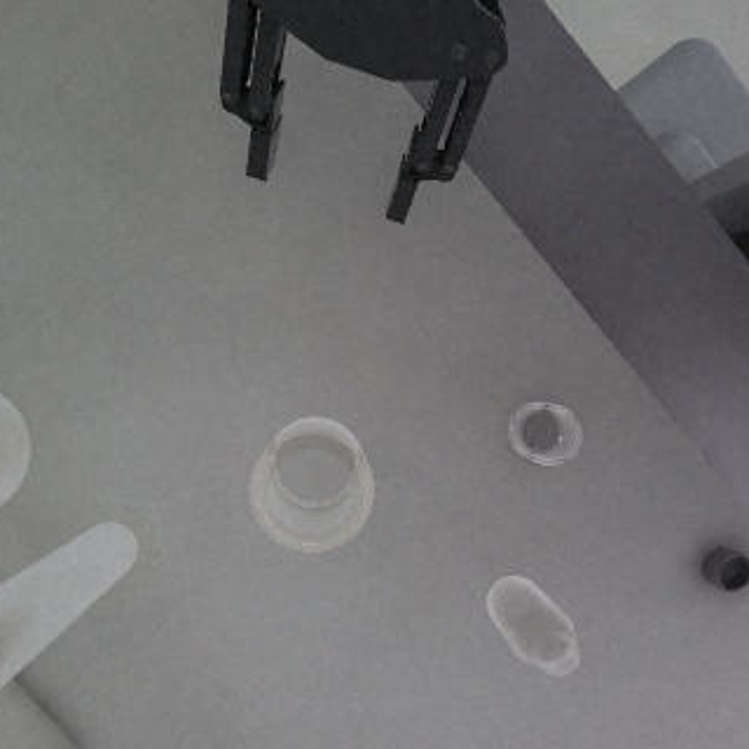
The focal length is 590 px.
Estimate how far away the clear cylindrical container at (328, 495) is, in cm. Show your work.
True size ≈ 5.4 cm
Edge pixels: (267, 533), (357, 442)
Size in the image = √((357 − 267)² + (533 − 442)²) = 128 px
Depth = focal length × true size / size in the image = 590 × 5.4 / 128 = 24.9 cm
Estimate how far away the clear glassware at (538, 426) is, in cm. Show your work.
True size ≈ 4.0 cm
Edge pixels: (519, 407), (570, 458)
Size in the image = √((570 − 519)² + (458 − 407)²) = 72 px
Depth = focal length × true size / size in the image = 590 × 4.0 / 72 = 32.8 cm
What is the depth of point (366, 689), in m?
0.339
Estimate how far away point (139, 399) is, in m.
0.327
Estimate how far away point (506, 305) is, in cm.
34.8
